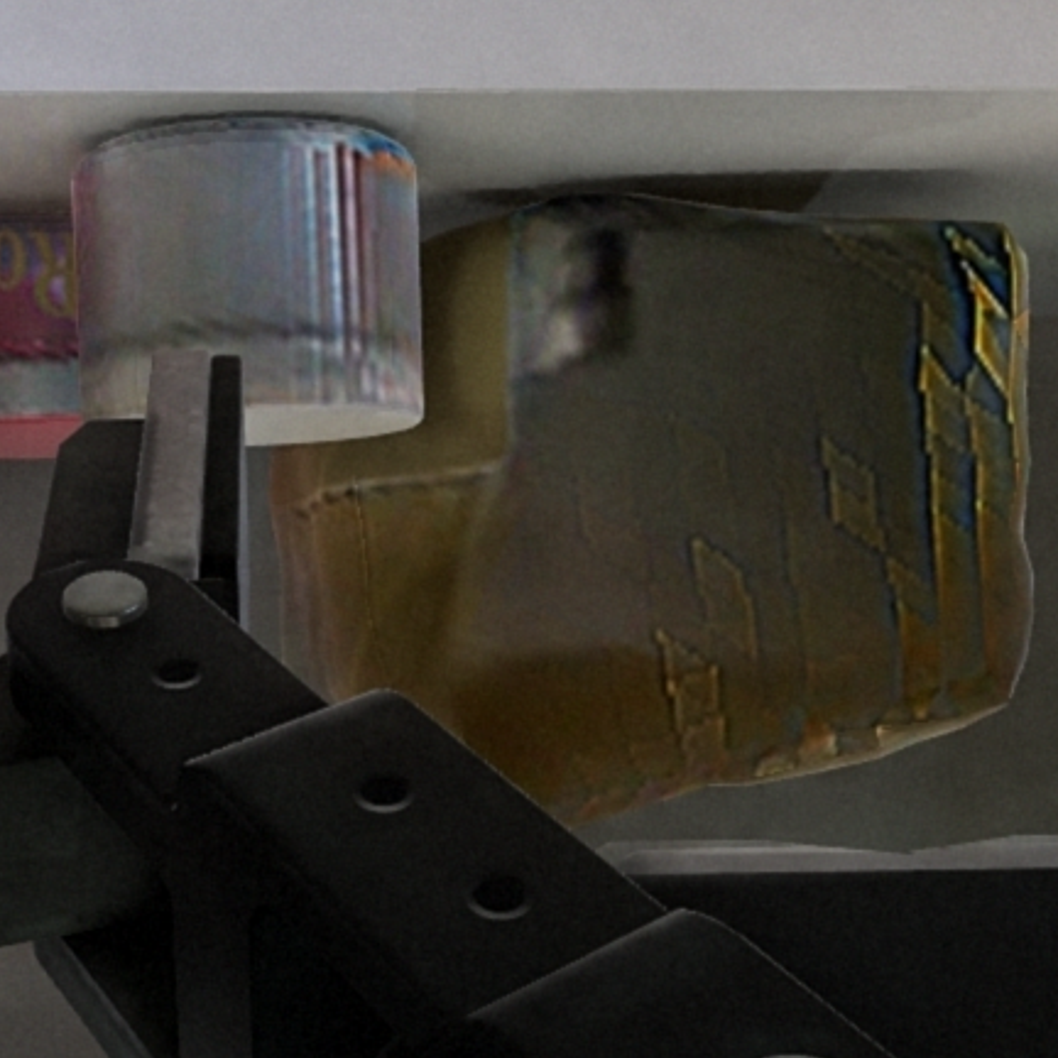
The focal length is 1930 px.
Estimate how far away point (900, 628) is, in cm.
28.3
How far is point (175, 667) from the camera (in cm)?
11.4
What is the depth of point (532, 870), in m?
0.089
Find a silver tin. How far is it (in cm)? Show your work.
Pixel: (145, 226)
Opposite edges: (73, 242), (418, 230)
Span in the image = √((418 − 73)² + (242 − 230)²) = 345 px
Physical span ≈ 4.6 cm
Depth = focal length × physical span / span in the image = 1930 × 4.6 / 345 = 25.7 cm
